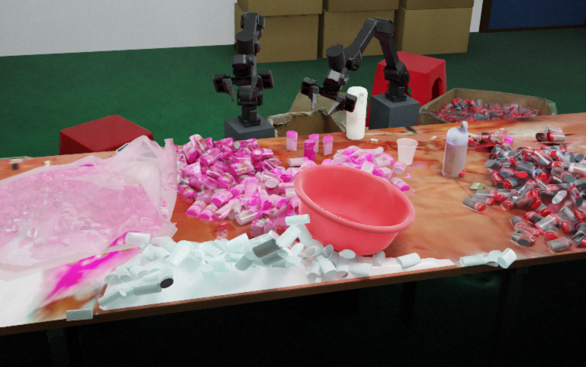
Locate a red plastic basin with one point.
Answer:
(361, 225)

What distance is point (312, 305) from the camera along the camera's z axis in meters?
2.94

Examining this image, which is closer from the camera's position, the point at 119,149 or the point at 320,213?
the point at 320,213

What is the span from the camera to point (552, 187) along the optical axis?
2284mm

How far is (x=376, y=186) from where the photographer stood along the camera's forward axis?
220.6 centimetres

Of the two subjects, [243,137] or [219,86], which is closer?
[219,86]

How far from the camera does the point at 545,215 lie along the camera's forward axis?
2.27 meters

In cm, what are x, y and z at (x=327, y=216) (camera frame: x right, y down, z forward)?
(8.6, 8.2, 194.0)

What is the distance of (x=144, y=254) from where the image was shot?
1.96 m

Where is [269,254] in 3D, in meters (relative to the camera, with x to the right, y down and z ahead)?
(-0.053, 0.162, 1.805)

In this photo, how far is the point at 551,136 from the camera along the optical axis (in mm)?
2747

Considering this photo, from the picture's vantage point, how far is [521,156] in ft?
8.24

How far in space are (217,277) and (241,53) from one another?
880 mm

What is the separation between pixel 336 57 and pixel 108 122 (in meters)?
1.27

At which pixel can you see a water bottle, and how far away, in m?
[455, 154], 2.448 m

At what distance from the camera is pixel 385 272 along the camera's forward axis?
2.00m

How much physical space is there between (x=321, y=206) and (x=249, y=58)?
554 mm

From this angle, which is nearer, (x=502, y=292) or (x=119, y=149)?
(x=502, y=292)

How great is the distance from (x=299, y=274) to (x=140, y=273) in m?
0.39
